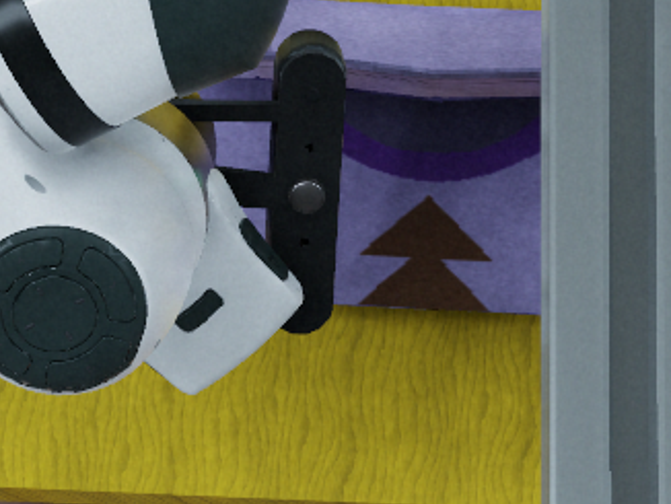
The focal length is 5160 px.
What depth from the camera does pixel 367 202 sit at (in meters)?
2.359

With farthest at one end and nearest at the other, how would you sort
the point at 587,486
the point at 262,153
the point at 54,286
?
1. the point at 262,153
2. the point at 54,286
3. the point at 587,486

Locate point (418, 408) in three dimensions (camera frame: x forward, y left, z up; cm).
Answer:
(233.4, -3.8, -7.1)

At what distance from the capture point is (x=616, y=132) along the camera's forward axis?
4.022 feet

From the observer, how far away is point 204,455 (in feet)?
7.629

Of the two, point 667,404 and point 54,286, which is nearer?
point 667,404

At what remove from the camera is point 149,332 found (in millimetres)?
1929

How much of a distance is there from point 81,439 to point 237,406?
0.072m

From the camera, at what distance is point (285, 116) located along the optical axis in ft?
6.829

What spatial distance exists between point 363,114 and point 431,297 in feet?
0.310

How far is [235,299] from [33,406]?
288 mm

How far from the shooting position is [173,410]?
233.3 cm

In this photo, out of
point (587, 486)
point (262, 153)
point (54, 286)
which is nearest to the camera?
point (587, 486)

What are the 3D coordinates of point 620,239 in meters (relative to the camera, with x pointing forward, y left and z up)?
(1.216, -0.067, 0.003)

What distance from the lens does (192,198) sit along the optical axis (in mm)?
2023

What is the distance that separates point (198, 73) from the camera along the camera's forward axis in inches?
76.20

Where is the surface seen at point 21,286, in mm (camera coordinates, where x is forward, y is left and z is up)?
(1913, 116, -13)

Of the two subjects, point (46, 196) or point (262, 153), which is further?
point (262, 153)

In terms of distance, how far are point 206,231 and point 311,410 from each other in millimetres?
300

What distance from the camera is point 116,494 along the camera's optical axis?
7.619ft

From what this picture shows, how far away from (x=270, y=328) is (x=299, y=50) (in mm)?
113

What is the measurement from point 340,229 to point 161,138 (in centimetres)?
33.9
